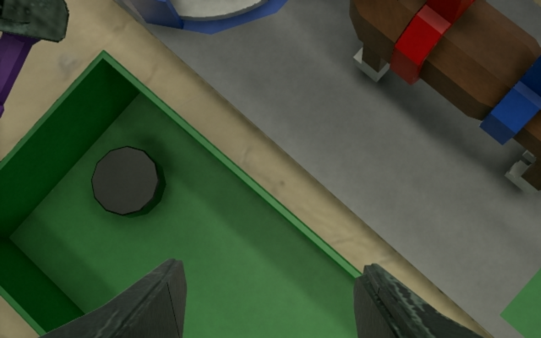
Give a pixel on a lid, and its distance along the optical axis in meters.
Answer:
(118, 181), 0.377 meters

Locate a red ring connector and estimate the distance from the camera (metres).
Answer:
(436, 25), 0.278 metres

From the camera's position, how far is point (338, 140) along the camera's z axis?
38.9 cm

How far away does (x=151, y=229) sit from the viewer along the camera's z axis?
40.0cm

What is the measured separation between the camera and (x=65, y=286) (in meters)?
0.399

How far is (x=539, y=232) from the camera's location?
36.6 centimetres

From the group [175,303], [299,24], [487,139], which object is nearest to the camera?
[175,303]

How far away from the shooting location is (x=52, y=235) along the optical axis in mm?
406

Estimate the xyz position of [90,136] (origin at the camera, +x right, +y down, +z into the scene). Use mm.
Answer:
(-117, -21, 403)

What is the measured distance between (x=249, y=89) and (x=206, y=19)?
56 mm

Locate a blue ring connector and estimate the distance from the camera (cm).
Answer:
[509, 126], 28.0 cm

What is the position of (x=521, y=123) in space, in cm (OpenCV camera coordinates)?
(11.2, -2.0, 27.6)

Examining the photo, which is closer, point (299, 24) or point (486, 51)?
point (486, 51)

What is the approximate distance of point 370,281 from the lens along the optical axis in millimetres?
129

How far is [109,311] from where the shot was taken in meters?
0.097

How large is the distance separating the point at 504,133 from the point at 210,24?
20.9cm

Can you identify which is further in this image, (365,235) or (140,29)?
(140,29)

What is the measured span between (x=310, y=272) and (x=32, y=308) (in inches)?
6.37

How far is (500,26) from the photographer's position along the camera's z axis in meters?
0.281

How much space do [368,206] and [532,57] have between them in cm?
13.8
